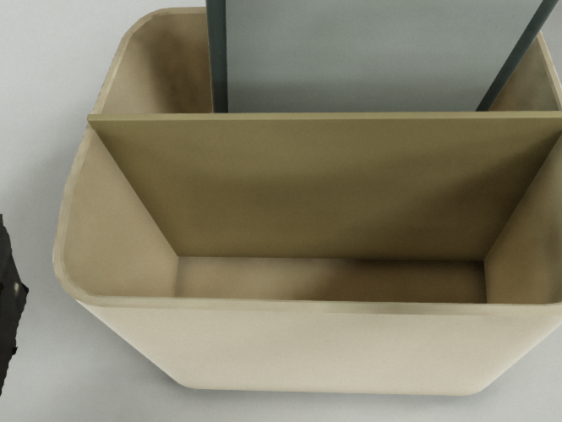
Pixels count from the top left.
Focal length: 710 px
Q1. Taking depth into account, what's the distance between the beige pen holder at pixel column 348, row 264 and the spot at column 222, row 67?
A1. Just about 10.2 cm.

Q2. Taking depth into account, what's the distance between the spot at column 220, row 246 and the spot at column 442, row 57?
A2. Just about 11.1 cm.

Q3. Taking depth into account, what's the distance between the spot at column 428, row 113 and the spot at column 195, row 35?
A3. Just about 8.9 cm.

